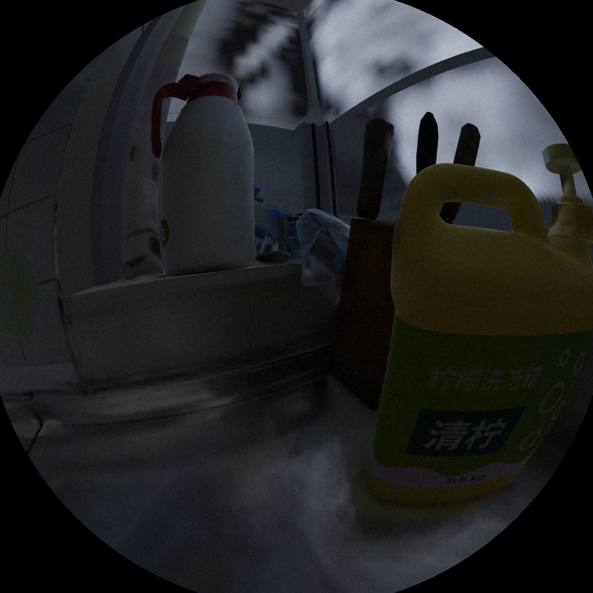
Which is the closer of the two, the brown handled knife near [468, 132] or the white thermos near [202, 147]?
brown handled knife
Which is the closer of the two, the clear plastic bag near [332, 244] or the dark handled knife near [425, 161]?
dark handled knife
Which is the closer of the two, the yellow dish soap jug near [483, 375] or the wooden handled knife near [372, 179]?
yellow dish soap jug
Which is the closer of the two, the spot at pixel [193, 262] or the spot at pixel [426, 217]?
spot at pixel [426, 217]
